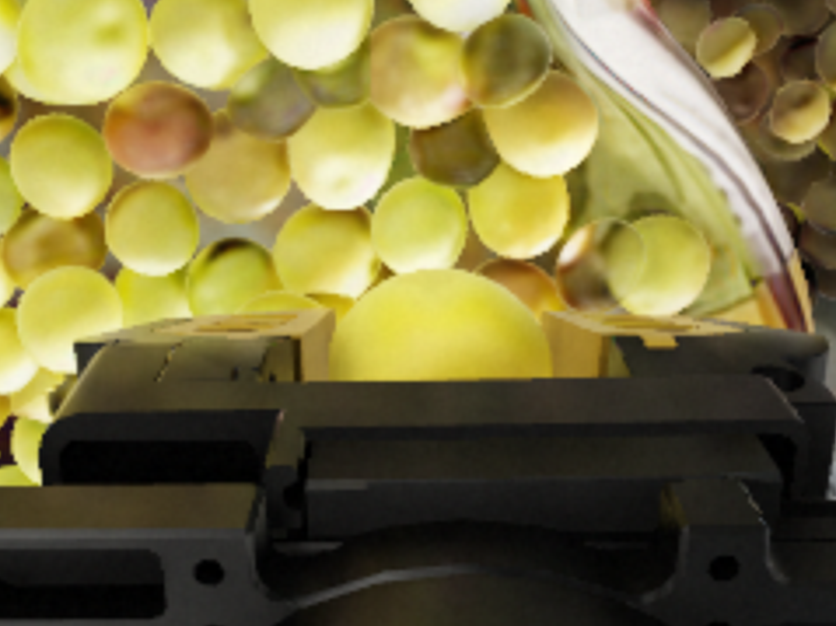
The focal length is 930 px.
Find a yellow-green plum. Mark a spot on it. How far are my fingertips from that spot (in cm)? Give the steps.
Where the fingertips would meet: at (437, 350), depth ≈ 17.5 cm
Yellow-green plum: at (327, 12), depth ≈ 28.5 cm
Ahead = object depth − fingertip depth = 28.5 − 17.5 = 11.0 cm
Right of the fingertips ≈ -3.1 cm
Down from the fingertips ≈ -8.4 cm
Total distance = √(ahead² + right² + down²) = √(11.0² + (-3.1)² + (-8.4)²) = 14.2 cm
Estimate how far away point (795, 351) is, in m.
0.107
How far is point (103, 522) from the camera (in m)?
0.073
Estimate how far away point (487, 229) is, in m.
0.318
